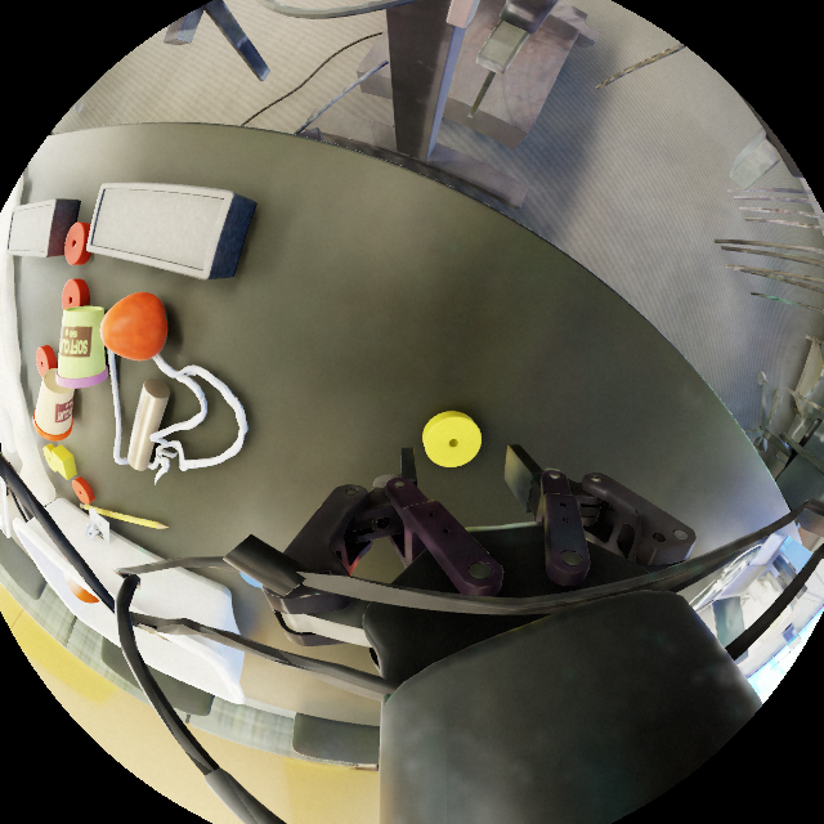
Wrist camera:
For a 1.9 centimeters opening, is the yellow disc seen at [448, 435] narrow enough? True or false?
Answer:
false
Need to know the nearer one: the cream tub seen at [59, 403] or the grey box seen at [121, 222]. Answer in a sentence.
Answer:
Of the cream tub seen at [59, 403] and the grey box seen at [121, 222], nearest the camera position is the grey box.
